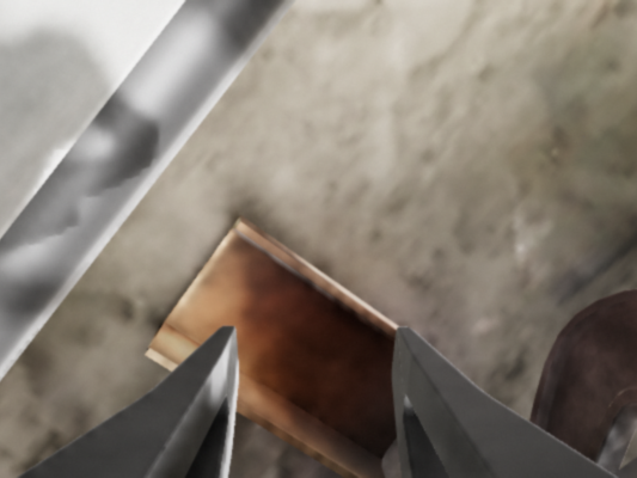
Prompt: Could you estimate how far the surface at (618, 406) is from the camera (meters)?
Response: 0.162 metres.

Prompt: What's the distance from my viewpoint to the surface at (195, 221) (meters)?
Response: 0.247 metres.

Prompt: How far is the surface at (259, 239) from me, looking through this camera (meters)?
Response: 0.221 metres.

